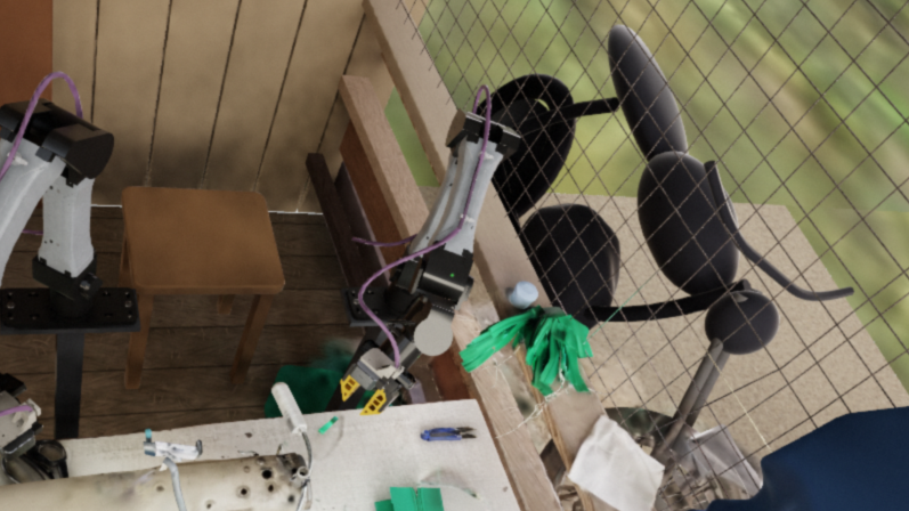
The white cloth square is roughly 15 cm across.
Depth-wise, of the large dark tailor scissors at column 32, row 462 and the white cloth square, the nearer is the large dark tailor scissors.
